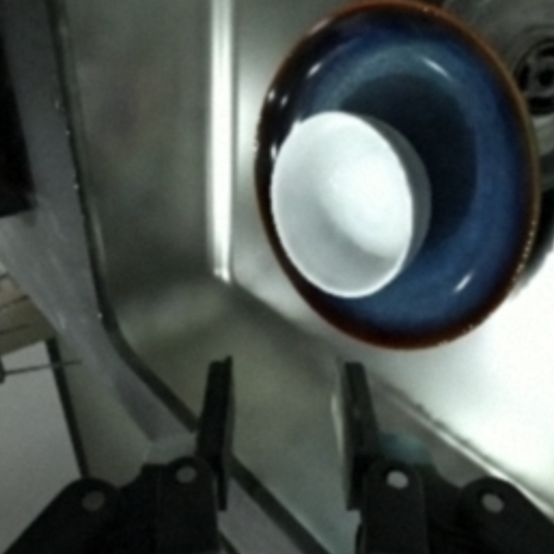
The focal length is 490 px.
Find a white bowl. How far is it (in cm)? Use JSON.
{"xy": [369, 236], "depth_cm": 35.5}
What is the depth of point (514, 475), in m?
0.347
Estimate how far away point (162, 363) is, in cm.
47.2
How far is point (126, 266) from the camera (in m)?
0.473
